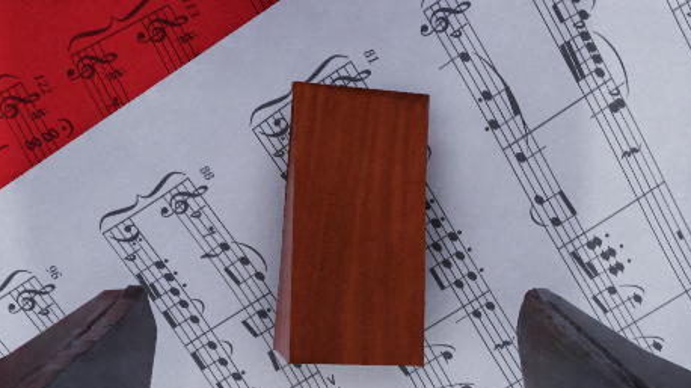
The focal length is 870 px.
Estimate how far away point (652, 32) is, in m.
0.184
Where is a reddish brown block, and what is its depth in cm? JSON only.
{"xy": [335, 240], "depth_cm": 18.2}
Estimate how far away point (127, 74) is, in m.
0.187
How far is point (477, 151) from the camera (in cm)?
19.0
